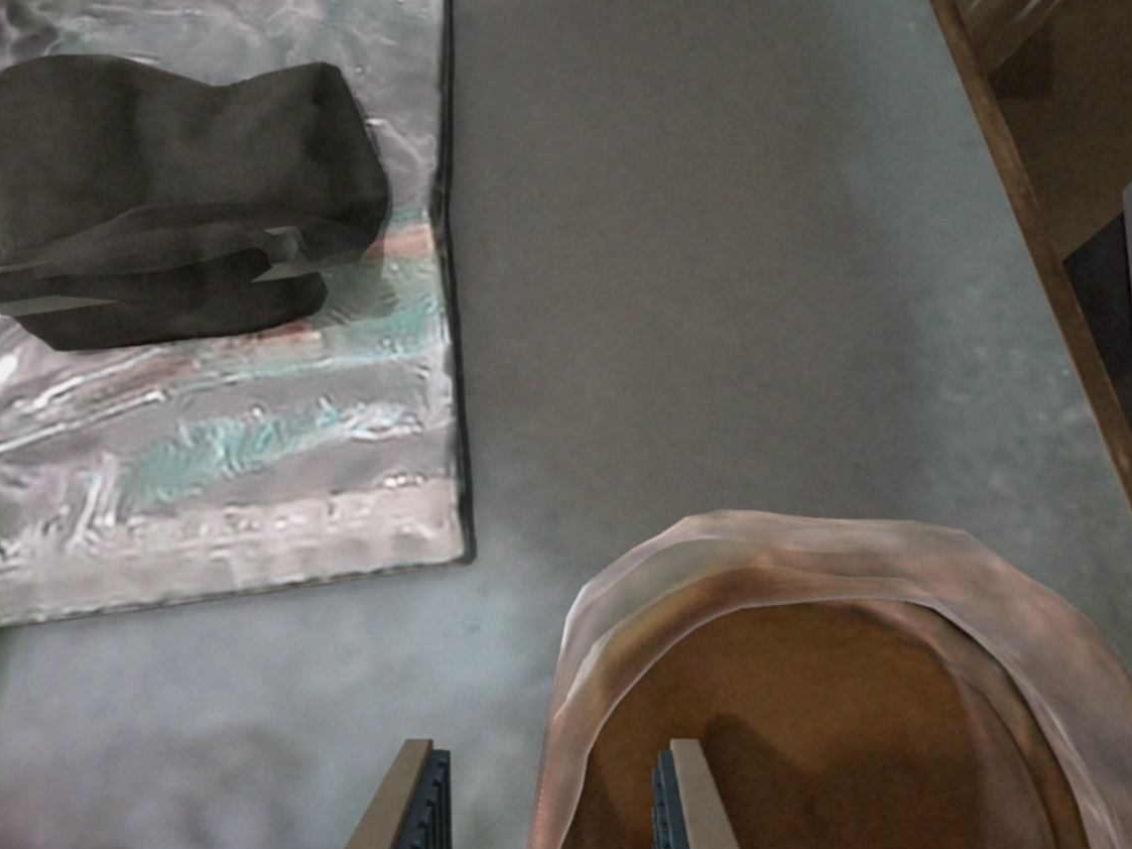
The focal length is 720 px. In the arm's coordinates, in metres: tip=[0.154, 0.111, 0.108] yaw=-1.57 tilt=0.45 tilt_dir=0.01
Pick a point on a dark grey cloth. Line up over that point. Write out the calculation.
Dark grey cloth: at (223, 192)
Spot straight below the gripper: (556, 791)
Gap right in the picture ≈ -0.127 m
Gap up in the picture ≈ 0.176 m
Picture right, in the arm's axes = (cos(yaw), sin(yaw)) = (cos(-1.57), sin(-1.57)) = (0.001, -1.000)
Picture up, in the arm's axes = (-sin(yaw), cos(yaw)) = (1.000, 0.001)
Move = gap right × picture right + gap up × picture up = -0.127 × (0.001, -1.000) + 0.176 × (1.000, 0.001) = (0.176, 0.127) m
Target = tip + move = (0.154, 0.111) + (0.176, 0.127) = (0.330, 0.238) m
Length of the move = √(0.176² + 0.127²) = 0.217 m
Lined up to begin with (within 0.02 m)? 0.217 ≥ 0.02, so no
